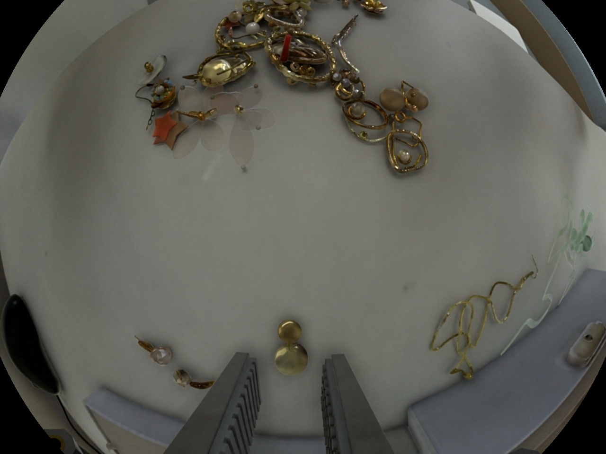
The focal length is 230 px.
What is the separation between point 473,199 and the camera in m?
0.087

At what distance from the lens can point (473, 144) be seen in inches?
3.41

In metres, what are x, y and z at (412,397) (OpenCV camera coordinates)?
(0.060, 0.094, 0.090)

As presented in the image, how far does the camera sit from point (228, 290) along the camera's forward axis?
88 mm

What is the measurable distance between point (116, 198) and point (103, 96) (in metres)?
0.075

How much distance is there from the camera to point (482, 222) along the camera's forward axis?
0.287ft

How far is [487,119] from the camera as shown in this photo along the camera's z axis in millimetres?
86

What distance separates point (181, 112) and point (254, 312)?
92 millimetres

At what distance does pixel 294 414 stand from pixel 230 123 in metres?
0.144

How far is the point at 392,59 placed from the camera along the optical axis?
86 millimetres

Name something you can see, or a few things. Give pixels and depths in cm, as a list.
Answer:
- beige round bead (391, 101): 7.8 cm
- gold disc earring (284, 359): 8.3 cm
- pale dangling earring (214, 142): 8.5 cm
- mint green ribbon necklace (529, 322): 8.5 cm
- gold hoop earring (360, 109): 8.0 cm
- jewelry tray (143, 421): 7.7 cm

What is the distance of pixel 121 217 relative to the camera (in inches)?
3.46

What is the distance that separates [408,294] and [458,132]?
0.082 metres

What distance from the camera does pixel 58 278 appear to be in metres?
0.089

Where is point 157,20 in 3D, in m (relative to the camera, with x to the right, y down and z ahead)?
(-0.099, -0.141, 0.085)
